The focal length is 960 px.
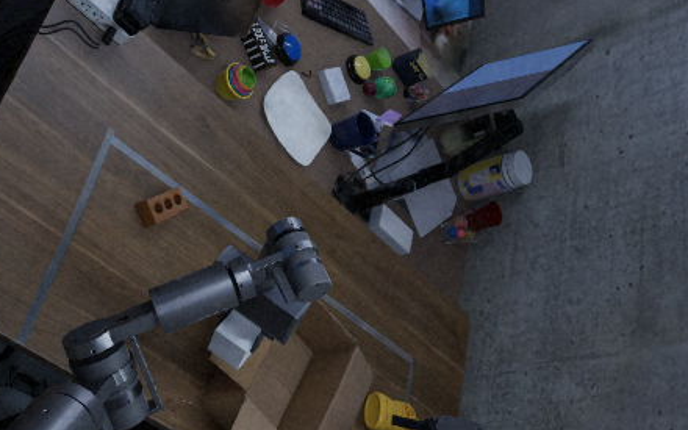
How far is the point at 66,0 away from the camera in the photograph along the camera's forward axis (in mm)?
1880

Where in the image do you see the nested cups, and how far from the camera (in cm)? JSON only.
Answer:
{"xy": [227, 83], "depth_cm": 219.6}

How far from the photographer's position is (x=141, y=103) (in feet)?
6.463

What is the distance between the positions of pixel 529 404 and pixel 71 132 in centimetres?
136.4

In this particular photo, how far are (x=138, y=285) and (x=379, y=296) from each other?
2.535 feet

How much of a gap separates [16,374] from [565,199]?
1.617 metres

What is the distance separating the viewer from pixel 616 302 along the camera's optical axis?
248.6 centimetres

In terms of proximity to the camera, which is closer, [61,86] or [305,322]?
[61,86]

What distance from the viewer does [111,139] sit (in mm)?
1886

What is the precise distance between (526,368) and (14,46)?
1.663 metres

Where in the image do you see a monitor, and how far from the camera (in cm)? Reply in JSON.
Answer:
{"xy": [530, 74], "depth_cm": 261.9}

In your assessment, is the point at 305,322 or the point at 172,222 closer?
the point at 172,222

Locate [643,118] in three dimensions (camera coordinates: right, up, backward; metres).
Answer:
(0.874, 0.283, -2.790)

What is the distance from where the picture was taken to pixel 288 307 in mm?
1521

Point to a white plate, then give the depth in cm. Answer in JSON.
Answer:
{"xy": [288, 99], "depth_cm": 242.4}

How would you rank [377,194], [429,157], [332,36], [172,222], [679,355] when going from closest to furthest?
1. [172,222]
2. [679,355]
3. [377,194]
4. [332,36]
5. [429,157]

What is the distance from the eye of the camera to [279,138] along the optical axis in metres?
2.343

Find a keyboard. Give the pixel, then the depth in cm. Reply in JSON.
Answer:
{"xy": [316, 10], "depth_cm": 259.3}

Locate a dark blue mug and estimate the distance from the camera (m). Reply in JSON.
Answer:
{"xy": [365, 132], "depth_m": 2.537}

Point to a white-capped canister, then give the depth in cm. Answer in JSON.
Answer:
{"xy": [493, 172], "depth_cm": 291.0}

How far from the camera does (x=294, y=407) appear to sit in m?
2.069

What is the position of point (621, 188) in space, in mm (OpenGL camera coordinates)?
(782, 75, -2693)

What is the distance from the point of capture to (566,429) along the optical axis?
2369 mm
